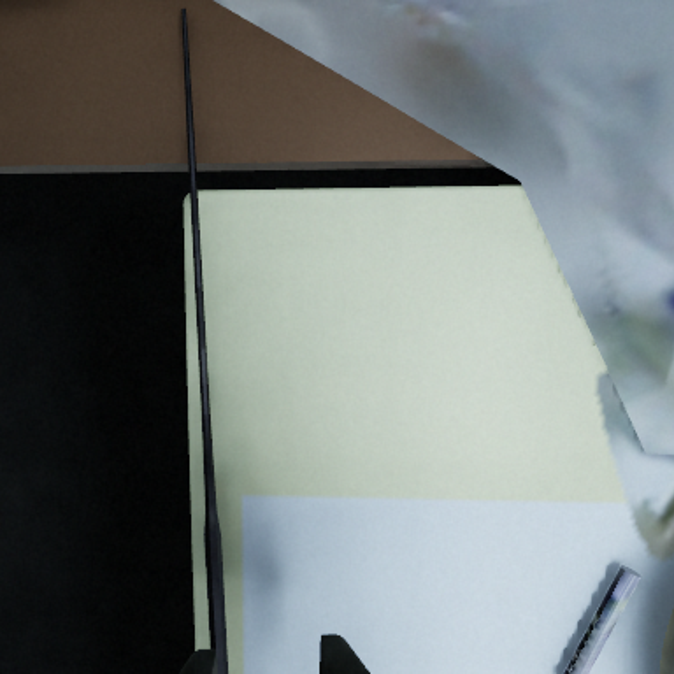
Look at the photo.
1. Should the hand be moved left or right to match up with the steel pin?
right
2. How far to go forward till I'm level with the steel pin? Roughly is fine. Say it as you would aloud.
one centimetre
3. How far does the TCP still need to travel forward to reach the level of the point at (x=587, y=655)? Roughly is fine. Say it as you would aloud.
one centimetre
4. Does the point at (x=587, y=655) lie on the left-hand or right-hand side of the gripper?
right
